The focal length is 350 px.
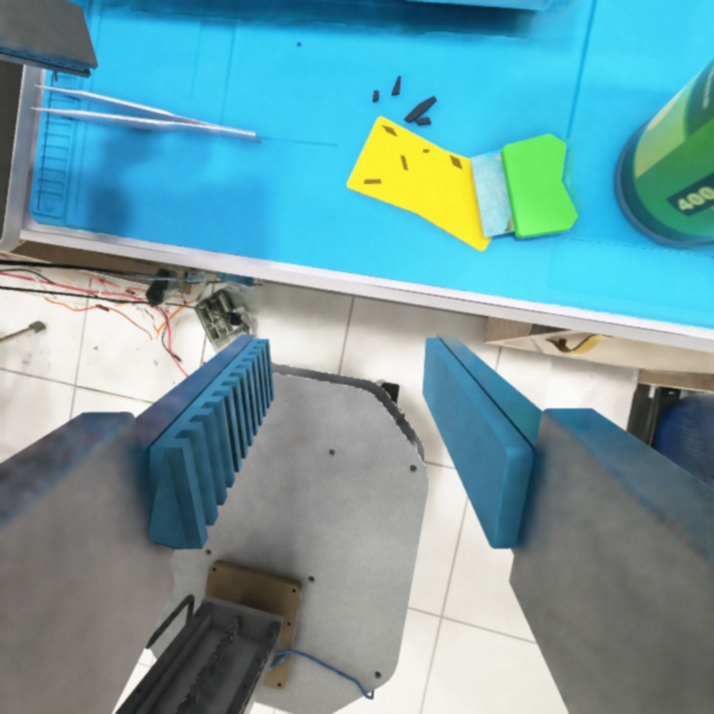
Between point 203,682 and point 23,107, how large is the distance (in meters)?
0.62

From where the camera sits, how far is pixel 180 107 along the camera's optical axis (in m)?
0.18

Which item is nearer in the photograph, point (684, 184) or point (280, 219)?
point (684, 184)

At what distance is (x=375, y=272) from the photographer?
0.17 m

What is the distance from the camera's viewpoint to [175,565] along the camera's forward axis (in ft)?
2.10

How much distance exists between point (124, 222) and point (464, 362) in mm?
208

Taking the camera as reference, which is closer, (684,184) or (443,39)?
(684,184)

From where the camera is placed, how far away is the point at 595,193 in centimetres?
15.7

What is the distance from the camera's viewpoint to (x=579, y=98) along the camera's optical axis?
0.16 m

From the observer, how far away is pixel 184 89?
183 mm

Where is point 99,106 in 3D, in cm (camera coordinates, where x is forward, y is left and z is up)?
(19.1, 14.2, 13.8)

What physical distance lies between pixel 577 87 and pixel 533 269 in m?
0.08

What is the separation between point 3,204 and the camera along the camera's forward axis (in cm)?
19.5

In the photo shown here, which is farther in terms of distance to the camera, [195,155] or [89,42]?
[195,155]

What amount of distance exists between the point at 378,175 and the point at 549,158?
7.7 cm

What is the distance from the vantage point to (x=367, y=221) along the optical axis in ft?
0.56

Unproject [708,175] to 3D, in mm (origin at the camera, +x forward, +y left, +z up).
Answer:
(113, -115, 59)
